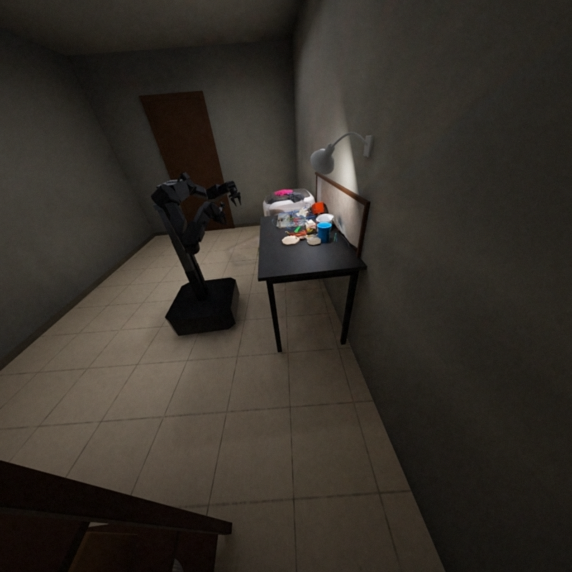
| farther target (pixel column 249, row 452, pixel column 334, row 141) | pixel column 334, row 141 |
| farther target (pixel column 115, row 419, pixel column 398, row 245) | pixel column 115, row 419 |
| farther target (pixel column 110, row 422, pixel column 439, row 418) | pixel column 110, row 422 |
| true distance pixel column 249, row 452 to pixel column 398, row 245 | 1.42 m |
